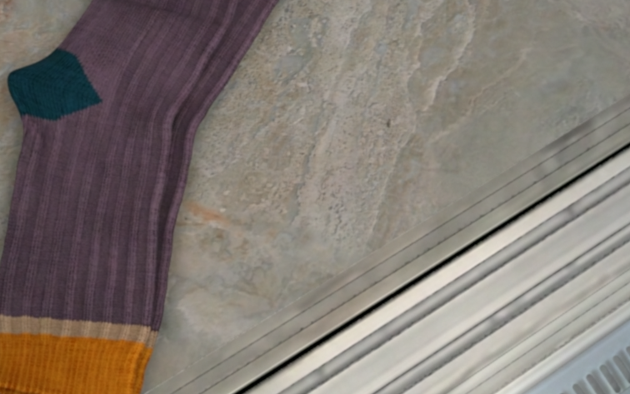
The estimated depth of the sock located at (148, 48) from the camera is 18.0 inches.
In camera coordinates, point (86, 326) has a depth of 16.4 inches.
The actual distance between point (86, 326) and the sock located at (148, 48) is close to 6.7 inches.
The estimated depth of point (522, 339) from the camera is 17.6 inches.
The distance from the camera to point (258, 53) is 18.7 inches.
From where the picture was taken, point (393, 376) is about 17.2 inches away.
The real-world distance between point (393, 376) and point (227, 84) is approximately 8.1 inches.
